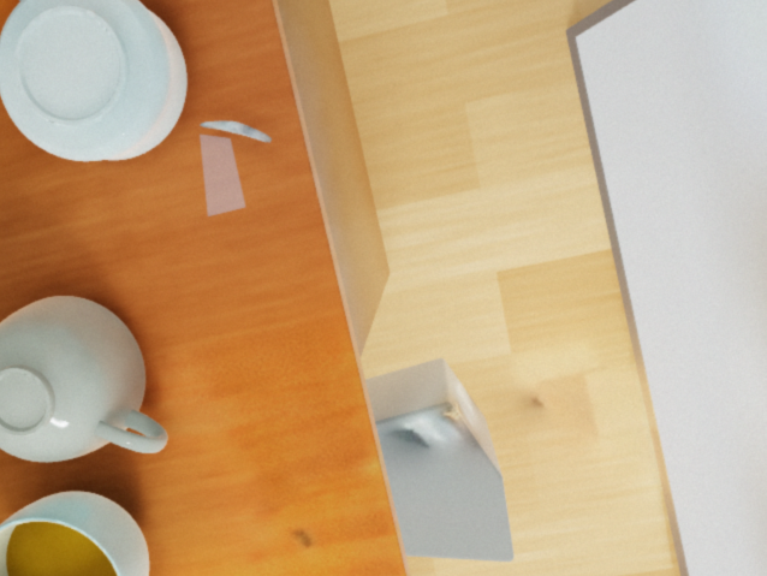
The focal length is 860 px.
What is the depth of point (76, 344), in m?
0.315
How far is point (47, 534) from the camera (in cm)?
34.1
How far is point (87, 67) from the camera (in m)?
0.292
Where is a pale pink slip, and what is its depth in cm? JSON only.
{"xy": [220, 160], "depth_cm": 32.7}
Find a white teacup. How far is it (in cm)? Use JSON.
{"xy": [87, 41], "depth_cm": 29.1}
